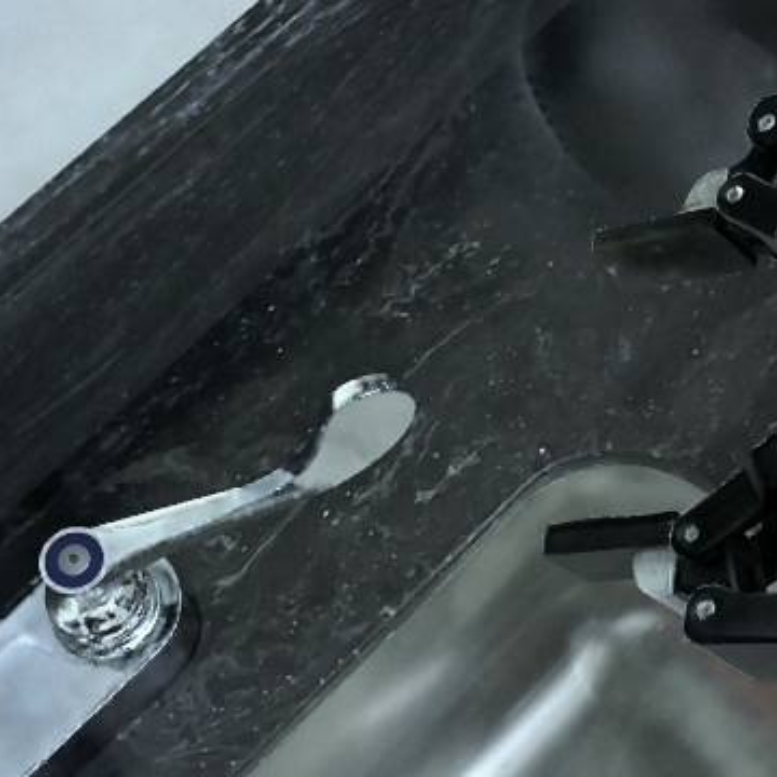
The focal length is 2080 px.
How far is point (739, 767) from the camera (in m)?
0.755
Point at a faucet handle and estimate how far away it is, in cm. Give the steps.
Position in the image: (344, 441)
Edges: (47, 585), (414, 396)
Apparent span = sqrt((414 - 47)^2 + (585 - 396)^2) = 413 px
True span: about 11.7 cm
Depth = focal length * true span / apparent span = 2080 * 11.7 / 413 = 58.9 cm
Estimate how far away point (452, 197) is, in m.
0.694
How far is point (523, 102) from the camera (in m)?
0.708
